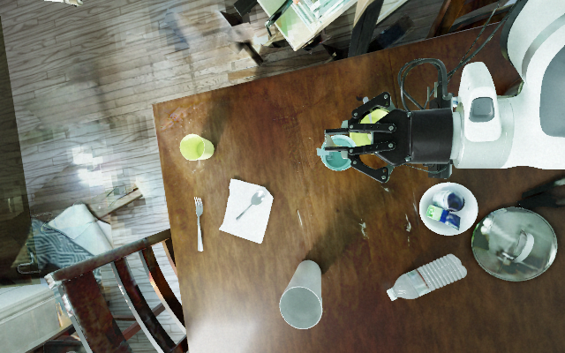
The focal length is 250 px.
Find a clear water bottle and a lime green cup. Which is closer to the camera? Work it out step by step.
Clear water bottle: pixel (419, 277), depth ~ 65.4 cm
Lime green cup: pixel (193, 143), depth ~ 78.9 cm
Comparison: 65.4 < 78.9
Closer to the camera: clear water bottle
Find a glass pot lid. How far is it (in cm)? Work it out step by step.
Location: (532, 237)
Endpoints: (514, 207), (514, 281)
Apparent size = 281 - 207 = 74 px
Actual size ~ 19.1 cm
Distance from the camera = focal length * actual size / apparent size = 250 * 19.1 / 74 = 64.5 cm
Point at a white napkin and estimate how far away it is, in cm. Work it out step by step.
Location: (258, 214)
Endpoints: (240, 237), (253, 184)
Apparent size = sqrt((253 - 240)**2 + (237 - 184)**2) = 55 px
Actual size ~ 16.8 cm
Distance from the camera = focal length * actual size / apparent size = 250 * 16.8 / 55 = 76.4 cm
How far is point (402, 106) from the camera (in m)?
0.703
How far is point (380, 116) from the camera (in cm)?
69.6
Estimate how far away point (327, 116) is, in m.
0.740
